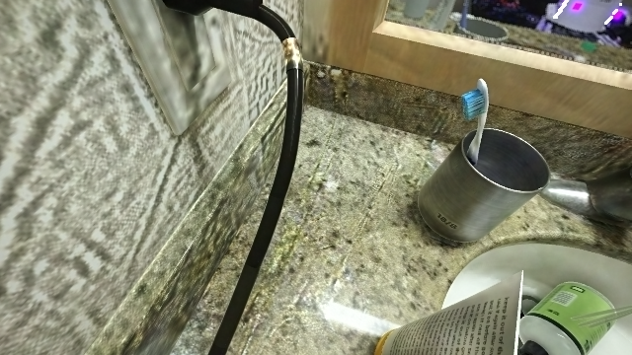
Along the viewing direction, how far away is the gray metal cup at 459,200 in millimeters? Digits only.
253
Where along the depth axis is the black power cord at 228,329, counting from the camera in millimeters? Digits only.
118
Tell me the distance from the camera to the spot at 170,99. (Unit: millimeters) Digits only.
157
How far away from the viewer does the toothbrush at 471,106 sit in millimeters? Digits only.
192
At what distance from the camera does the spot at 393,38 appear in millimeters? Digits only.
318
Which is the more faraway one, the spot at 436,56 or the spot at 254,266?
spot at 436,56
